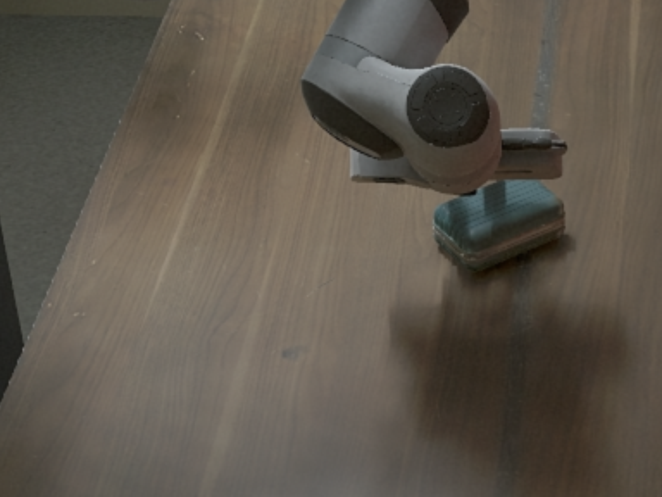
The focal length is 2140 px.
Q1. Let me know whether the surface at <176, 159> is farther from the camera than 1.3 m.
A1. yes

Q2. i need the depth for the teal case located at <487, 240>
In m, please. A rough figure will do.
A2. Estimated at 2.1 m.

Q3. How much distance separates the camera from the surface at <605, 254>? In m, please. A rough figure will do.
A3. Close to 2.1 m.

